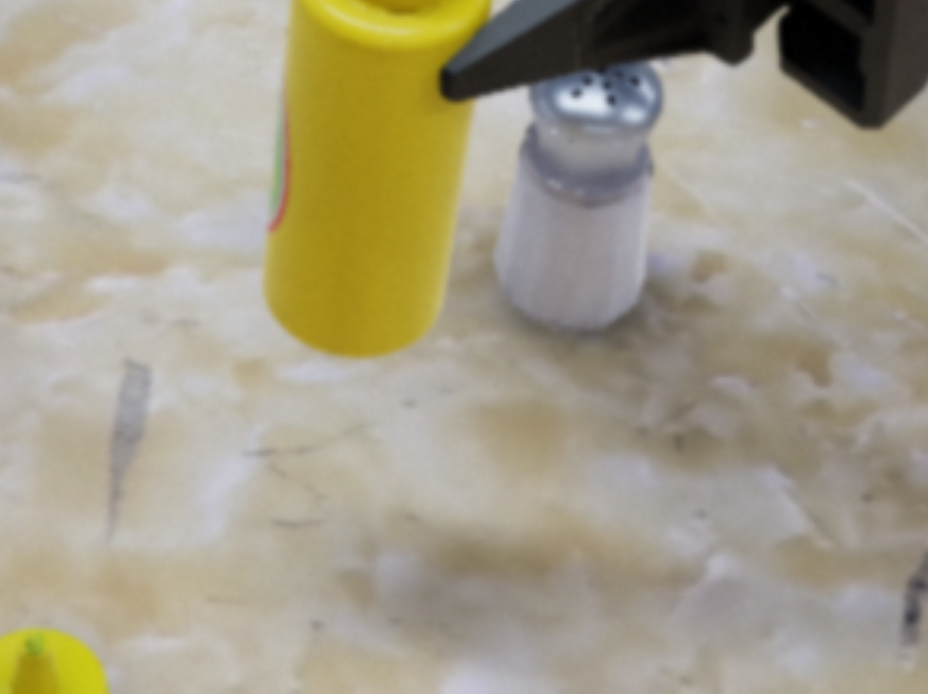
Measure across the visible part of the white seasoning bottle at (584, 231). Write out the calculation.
True size ≈ 4.2 cm
Opposite edges: (503, 218), (645, 242)
Size in pixels = √((645 - 503)² + (242 - 218)²) = 144 px
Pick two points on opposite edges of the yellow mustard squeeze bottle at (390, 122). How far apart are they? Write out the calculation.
True size ≈ 4.7 cm
Opposite edges: (278, 104), (471, 136)
Size in pixels = √((471 - 278)² + (136 - 104)²) = 196 px
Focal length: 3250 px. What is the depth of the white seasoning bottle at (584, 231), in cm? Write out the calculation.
Distance from the camera = focal length · true size / size in pixels = 3250 · 4.2 / 144 = 94.8 cm
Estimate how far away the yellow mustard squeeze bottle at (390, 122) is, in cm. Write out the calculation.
Distance from the camera = focal length · true size / size in pixels = 3250 · 4.7 / 196 = 77.9 cm
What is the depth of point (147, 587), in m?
0.899
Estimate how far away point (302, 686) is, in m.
0.881
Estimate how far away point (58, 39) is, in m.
1.032
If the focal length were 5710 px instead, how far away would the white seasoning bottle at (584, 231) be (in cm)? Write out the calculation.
Distance from the camera = focal length · true size / size in pixels = 5710 · 4.2 / 144 = 166.5 cm
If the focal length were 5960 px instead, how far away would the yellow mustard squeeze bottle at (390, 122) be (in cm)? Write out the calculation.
Distance from the camera = focal length · true size / size in pixels = 5960 · 4.7 / 196 = 142.9 cm
